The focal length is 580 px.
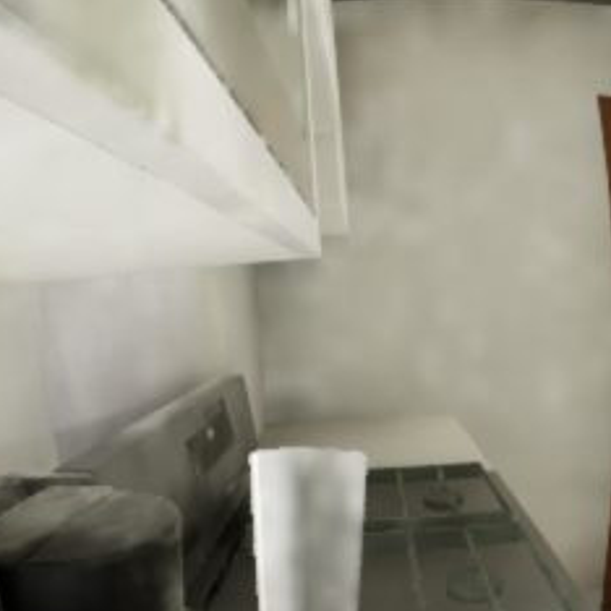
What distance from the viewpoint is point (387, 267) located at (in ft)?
6.465

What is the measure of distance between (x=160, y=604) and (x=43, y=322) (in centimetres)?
42.7

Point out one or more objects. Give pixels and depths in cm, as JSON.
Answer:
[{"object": "black coffee maker", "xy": [19, 580], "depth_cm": 25.8}, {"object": "fork", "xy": [312, 497], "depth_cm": 9.1}]

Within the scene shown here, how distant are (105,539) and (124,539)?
0.011m

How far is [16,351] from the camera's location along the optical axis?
0.569 m

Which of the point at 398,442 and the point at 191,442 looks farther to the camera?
the point at 398,442

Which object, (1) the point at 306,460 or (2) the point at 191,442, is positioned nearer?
(1) the point at 306,460

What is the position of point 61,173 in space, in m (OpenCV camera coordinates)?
(-0.072, -0.040, 0.159)

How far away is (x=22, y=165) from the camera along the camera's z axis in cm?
14.4

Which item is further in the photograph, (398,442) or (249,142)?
(398,442)

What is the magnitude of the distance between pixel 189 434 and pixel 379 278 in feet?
4.015

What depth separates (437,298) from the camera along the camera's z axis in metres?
1.955

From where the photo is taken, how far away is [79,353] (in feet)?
2.342

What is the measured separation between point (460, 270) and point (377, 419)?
58.9 cm

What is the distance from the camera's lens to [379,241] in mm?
1972

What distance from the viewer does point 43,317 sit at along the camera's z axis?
630 millimetres

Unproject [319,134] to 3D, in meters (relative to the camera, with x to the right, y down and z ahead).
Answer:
(0.031, -0.393, 1.293)

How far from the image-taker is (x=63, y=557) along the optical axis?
26.7cm
